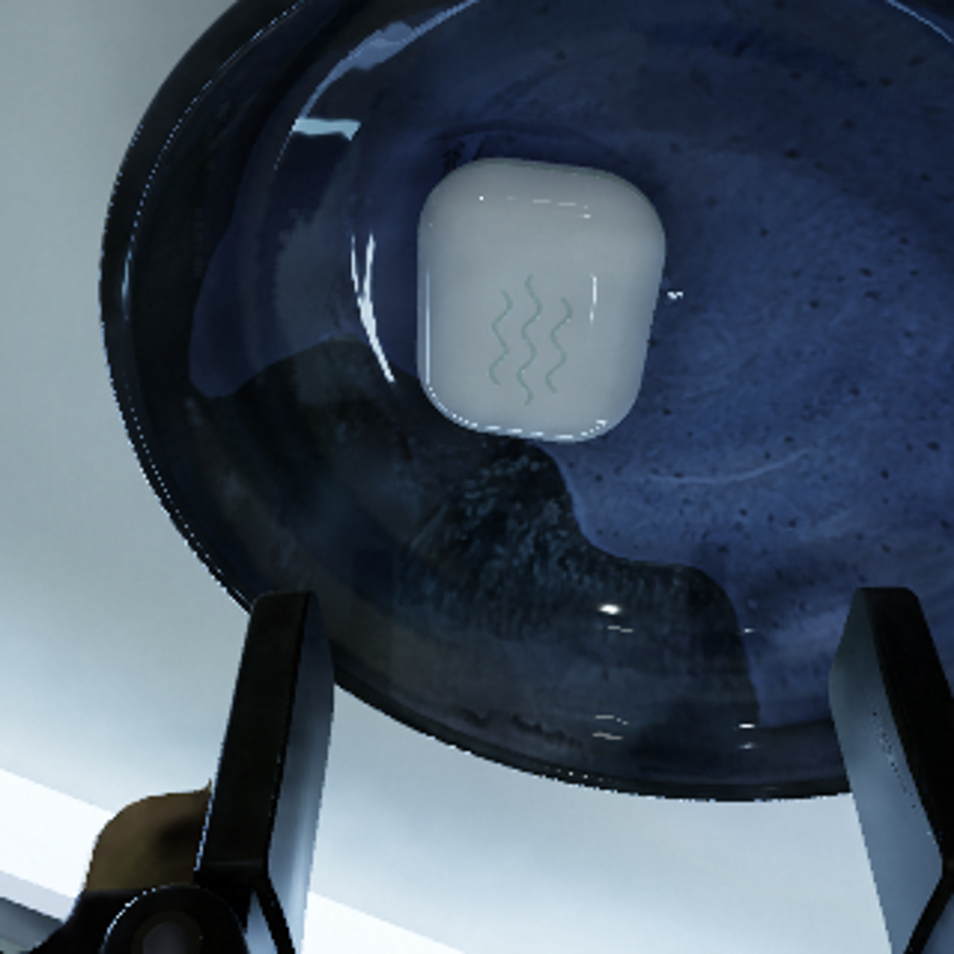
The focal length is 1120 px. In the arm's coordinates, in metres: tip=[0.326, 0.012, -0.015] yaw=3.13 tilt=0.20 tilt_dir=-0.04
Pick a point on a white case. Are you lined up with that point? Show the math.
White case: pixel (541, 272)
Going straight down, the gripper lands at: (648, 278)
Offset right in the picture: about -0.018 m
Offset up in the picture: about 0.003 m
Picture right, in the arm's axes = (cos(yaw), sin(yaw)) = (cos(3.13), sin(3.13)) = (-1.000, 0.012)
Picture up, in the arm's axes = (-sin(yaw), cos(yaw)) = (-0.012, -1.000)
Move = offset right * picture right + offset up * picture up = -0.018 * (-1.000, 0.012) + 0.003 * (-0.012, -1.000) = (0.018, -0.003) m
New position = tip + move = (0.326, 0.012) + (0.018, -0.003) = (0.344, 0.009) m
Length of the move = sqrt(0.018^2 + (-0.003)^2) = 0.018 m
Lined up (within 0.02 m)? 0.018 < 0.02, so yes
